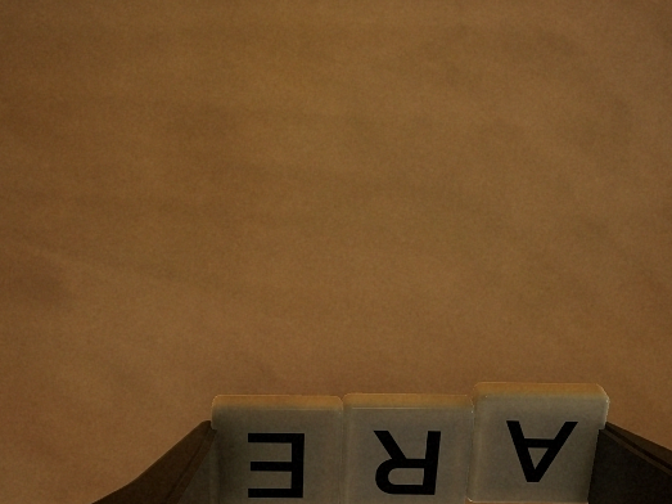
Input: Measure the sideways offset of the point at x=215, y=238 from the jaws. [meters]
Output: 0.033 m left or so.
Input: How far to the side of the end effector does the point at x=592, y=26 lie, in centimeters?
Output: That's 3.6 cm right.
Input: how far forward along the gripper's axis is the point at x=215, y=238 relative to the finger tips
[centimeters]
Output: Something like 4.0 cm.
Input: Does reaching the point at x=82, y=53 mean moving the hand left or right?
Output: Left, as far as I can tell.
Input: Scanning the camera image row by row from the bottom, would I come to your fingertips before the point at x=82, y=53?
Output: Yes.
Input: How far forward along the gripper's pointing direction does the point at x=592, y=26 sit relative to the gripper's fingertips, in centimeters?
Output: 2.4 cm forward.
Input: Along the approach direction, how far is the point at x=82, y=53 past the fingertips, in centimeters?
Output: Around 2.5 cm forward.
